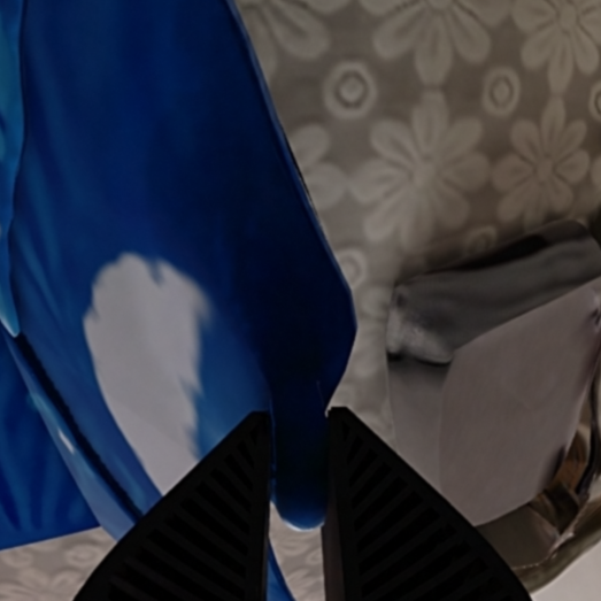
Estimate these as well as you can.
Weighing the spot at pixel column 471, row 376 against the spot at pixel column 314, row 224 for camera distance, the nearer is the spot at pixel column 314, row 224.
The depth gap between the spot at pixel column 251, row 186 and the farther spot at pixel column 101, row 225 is 0.044 metres.
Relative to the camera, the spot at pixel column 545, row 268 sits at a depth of 0.305 metres.
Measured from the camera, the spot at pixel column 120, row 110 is 0.104 metres away.
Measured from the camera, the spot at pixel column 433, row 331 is 0.286 metres away.
